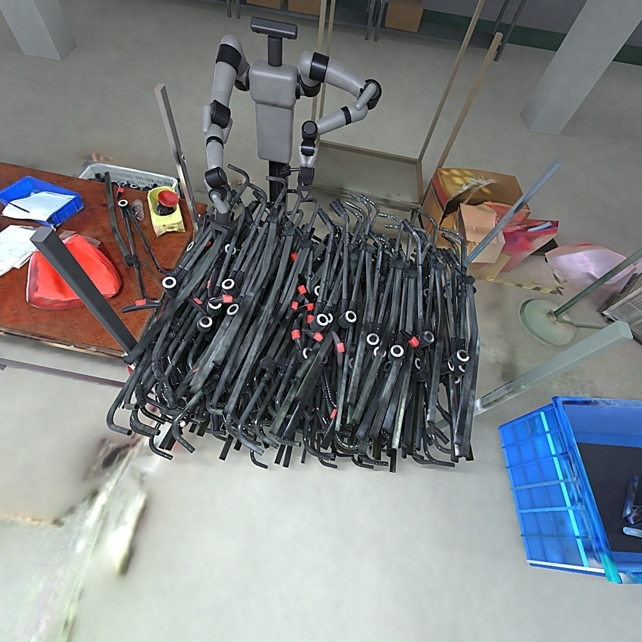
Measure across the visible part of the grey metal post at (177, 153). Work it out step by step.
True size ≈ 57.5 cm
Opposite edges: (158, 83), (199, 228)
Apparent size = sqrt((199 - 158)^2 + (228 - 83)^2) = 151 px
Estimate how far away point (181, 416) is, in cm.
114.7
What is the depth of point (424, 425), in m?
1.475
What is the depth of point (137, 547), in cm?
154.9
